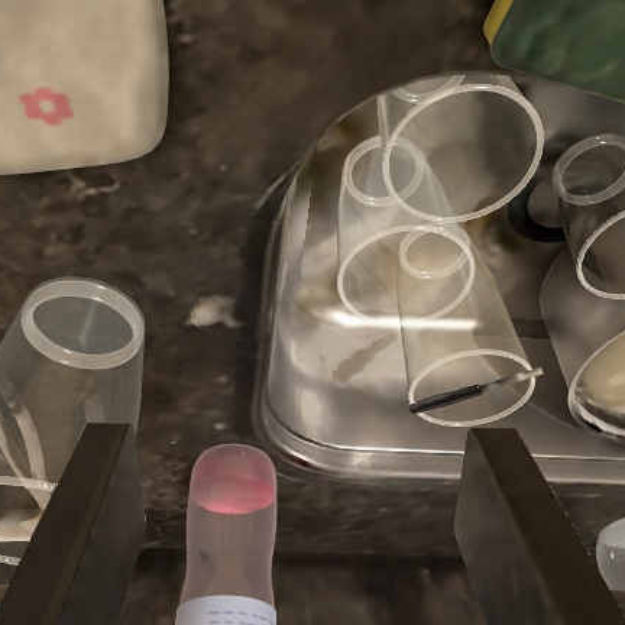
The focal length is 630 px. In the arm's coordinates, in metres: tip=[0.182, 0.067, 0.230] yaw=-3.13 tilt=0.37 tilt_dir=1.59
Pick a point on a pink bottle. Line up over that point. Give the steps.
Pink bottle: at (227, 560)
Going straight down, the gripper lands at: (287, 11)
Gap right in the image ≈ -0.036 m
Gap up in the image ≈ -0.296 m
Image right, in the arm's axes = (cos(yaw), sin(yaw)) = (cos(-3.13), sin(-3.13)) = (-1.000, -0.012)
Image up, in the arm's axes = (-sin(yaw), cos(yaw)) = (0.012, -1.000)
Move = gap right * image right + gap up * image up = -0.036 * (-1.000, -0.012) + (-0.296) * (0.012, -1.000) = (0.032, 0.296) m
Goal = tip + move = (0.182, 0.067) + (0.032, 0.296) = (0.214, 0.363) m
Length of the move = sqrt(0.032^2 + 0.296^2) = 0.298 m
Lined up to begin with (within 0.02 m)? 0.298 >= 0.02, so no
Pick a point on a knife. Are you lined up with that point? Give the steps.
Knife: at (460, 397)
Going straight down, the gripper lands at: (287, 11)
Gap right in the image ≈ 0.112 m
Gap up in the image ≈ -0.239 m
Image right, in the arm's axes = (cos(yaw), sin(yaw)) = (cos(-3.13), sin(-3.13)) = (-1.000, -0.012)
Image up, in the arm's axes = (-sin(yaw), cos(yaw)) = (0.012, -1.000)
Move = gap right * image right + gap up * image up = 0.112 * (-1.000, -0.012) + (-0.239) * (0.012, -1.000) = (-0.115, 0.238) m
Goal = tip + move = (0.182, 0.067) + (-0.115, 0.238) = (0.067, 0.305) m
Length of the move = sqrt((-0.115)^2 + 0.238^2) = 0.264 m
Lined up (within 0.02 m)? 0.264 >= 0.02, so no
